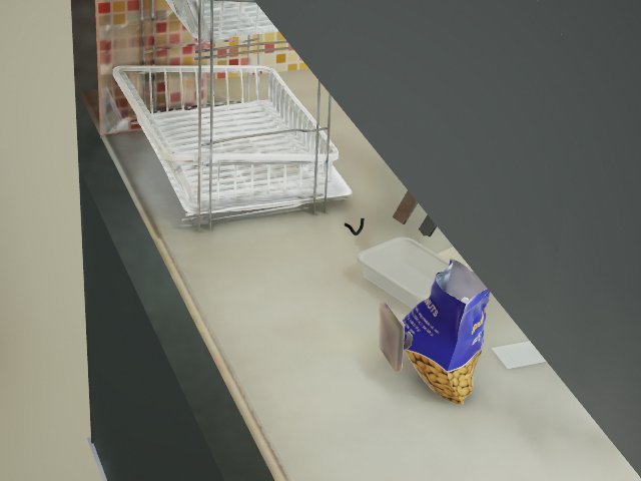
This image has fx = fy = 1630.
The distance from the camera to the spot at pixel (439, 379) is 2.37 meters.
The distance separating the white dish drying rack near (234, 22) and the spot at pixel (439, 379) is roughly 0.73 meters.
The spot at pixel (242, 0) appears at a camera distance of 2.63 meters.
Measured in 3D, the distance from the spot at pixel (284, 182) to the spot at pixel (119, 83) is 0.39 meters.
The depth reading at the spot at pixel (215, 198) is 2.82 meters.
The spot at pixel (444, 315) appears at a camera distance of 2.34 meters.
